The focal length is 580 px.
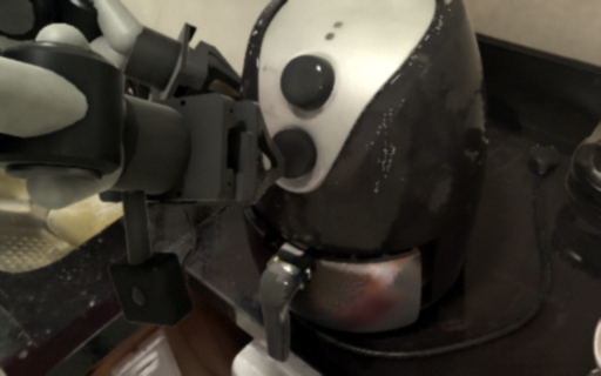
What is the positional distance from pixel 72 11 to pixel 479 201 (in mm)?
449

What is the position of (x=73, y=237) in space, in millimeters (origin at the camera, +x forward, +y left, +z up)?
(1108, 437, -96)

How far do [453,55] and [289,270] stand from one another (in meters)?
0.249

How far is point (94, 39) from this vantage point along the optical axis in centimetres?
59.1

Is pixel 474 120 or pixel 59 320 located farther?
pixel 59 320

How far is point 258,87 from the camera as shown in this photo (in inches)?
20.52

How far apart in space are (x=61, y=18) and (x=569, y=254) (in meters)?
0.619

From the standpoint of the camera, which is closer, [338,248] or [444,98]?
[444,98]

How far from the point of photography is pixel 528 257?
68.5 cm

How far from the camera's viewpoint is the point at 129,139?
1.044 feet

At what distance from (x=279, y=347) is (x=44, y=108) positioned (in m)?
0.418

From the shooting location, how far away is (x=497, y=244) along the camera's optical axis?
0.705m

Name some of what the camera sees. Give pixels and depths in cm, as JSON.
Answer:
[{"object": "dark cord", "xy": [545, 154], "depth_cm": 79.3}, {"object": "container handle", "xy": [282, 274], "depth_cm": 55.8}]

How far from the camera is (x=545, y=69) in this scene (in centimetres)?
87.1

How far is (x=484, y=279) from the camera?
66.9cm

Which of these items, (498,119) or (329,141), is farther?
(498,119)

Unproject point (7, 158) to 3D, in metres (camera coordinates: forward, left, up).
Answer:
(0.242, 0.123, 0.013)

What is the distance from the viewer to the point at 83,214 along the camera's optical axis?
1159 mm
